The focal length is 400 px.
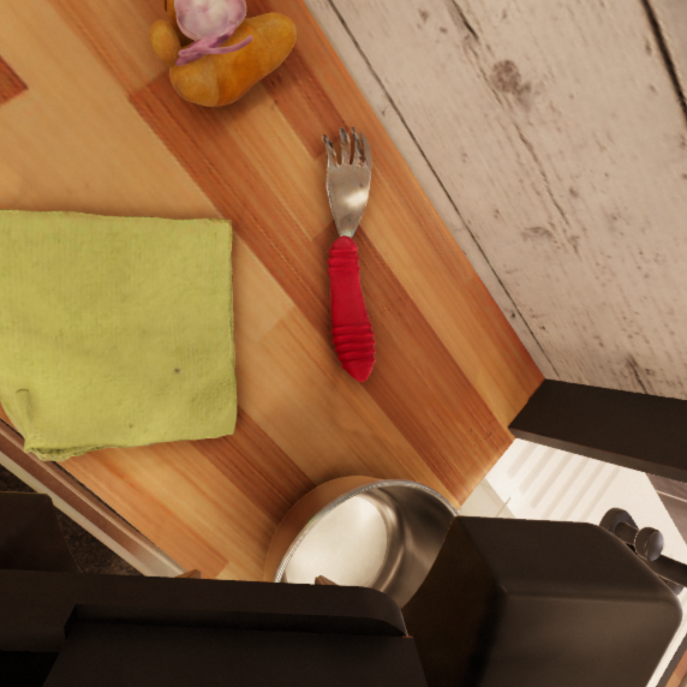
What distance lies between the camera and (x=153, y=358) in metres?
0.171

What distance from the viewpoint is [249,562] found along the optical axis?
210 millimetres

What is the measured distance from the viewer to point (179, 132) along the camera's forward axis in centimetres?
18.1

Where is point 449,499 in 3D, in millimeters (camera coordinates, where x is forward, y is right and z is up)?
(280, 62, -104)

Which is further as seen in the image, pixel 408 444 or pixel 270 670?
pixel 408 444

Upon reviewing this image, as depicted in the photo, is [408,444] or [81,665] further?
[408,444]

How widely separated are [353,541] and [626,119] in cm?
23.4

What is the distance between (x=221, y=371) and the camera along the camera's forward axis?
0.613 ft

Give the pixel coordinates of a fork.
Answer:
[353, 201]

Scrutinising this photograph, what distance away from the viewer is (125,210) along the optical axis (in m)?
0.170

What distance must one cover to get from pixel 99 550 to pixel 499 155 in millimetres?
786

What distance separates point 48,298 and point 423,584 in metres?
0.170

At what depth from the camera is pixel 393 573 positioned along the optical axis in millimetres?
254

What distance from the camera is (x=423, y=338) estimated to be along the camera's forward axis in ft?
0.854

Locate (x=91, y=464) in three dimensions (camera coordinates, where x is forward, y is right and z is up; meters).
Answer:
(0.168, -0.121, -0.057)

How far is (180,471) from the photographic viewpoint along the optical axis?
0.189m

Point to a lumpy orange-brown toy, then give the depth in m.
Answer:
(223,41), 0.158 m

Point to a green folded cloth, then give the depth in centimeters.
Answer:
(137, 357), 16.7 centimeters

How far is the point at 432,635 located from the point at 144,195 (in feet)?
0.631
